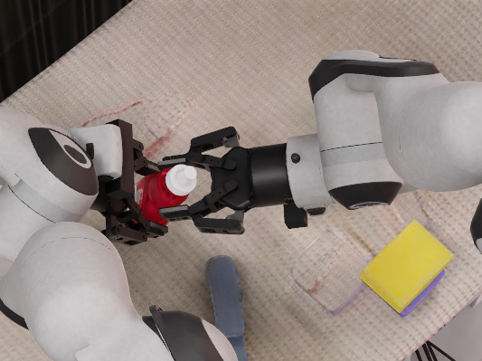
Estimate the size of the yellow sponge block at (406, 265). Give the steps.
Real span ≈ 10.4 cm
Edge pixels: (378, 294), (434, 237)
Apparent span = √((434 - 378)² + (294 - 237)²) = 80 px
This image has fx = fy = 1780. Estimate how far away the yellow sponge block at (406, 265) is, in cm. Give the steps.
Depth = focal length × real span / apparent span = 1780 × 10.4 / 80 = 231.4 cm
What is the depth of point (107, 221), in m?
2.187
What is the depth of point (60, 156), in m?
1.989
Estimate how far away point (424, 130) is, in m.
1.769
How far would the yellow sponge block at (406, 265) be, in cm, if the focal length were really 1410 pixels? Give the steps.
Depth = focal length × real span / apparent span = 1410 × 10.4 / 80 = 183.3 cm
